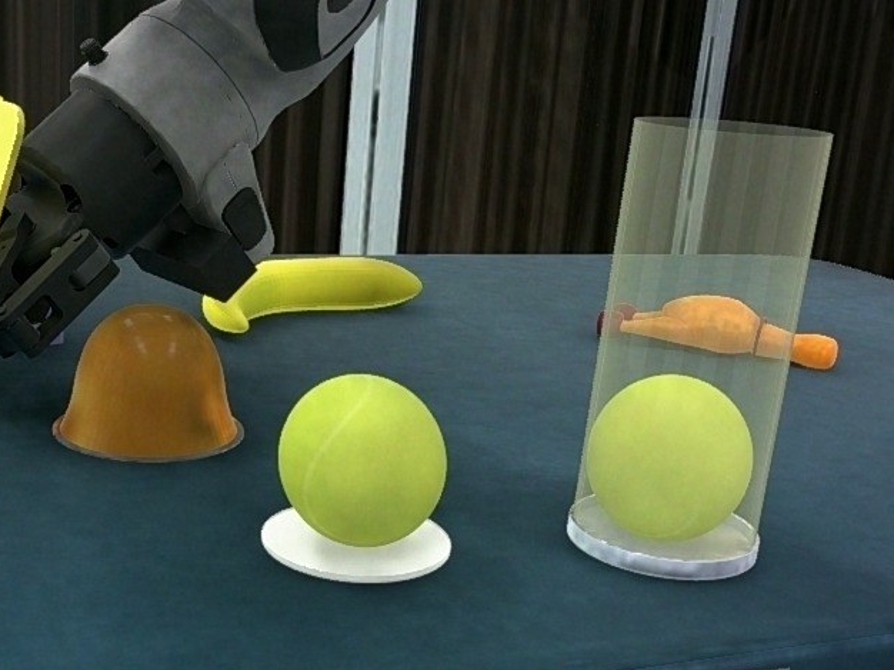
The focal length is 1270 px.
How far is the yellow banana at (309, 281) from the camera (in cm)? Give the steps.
Actual span: about 3.5 cm
Edge pixels: (305, 258), (314, 309)
Apparent span = sqrt((314 - 305)^2 + (309 - 258)^2) = 52 px
Depth = focal length * actual span / apparent span = 1270 * 3.5 / 52 = 85.5 cm
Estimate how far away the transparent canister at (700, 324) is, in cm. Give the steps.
Actual span: about 16.7 cm
Edge pixels: (659, 576), (734, 121)
Apparent span = sqrt((734 - 659)^2 + (576 - 121)^2) = 461 px
Depth = focal length * actual span / apparent span = 1270 * 16.7 / 461 = 46.0 cm
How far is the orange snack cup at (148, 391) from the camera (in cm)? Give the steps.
Actual span: about 7.4 cm
Edge pixels: (148, 304), (148, 462)
Apparent span = 462 - 304 = 158 px
Depth = focal length * actual span / apparent span = 1270 * 7.4 / 158 = 59.5 cm
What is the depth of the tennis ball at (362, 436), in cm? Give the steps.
Actual span: about 6.3 cm
Edge pixels: (362, 374), (362, 547)
Apparent span = 547 - 374 = 173 px
Depth = focal length * actual span / apparent span = 1270 * 6.3 / 173 = 46.2 cm
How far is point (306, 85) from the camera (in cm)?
65.9
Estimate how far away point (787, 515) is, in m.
0.548
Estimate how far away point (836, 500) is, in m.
0.569
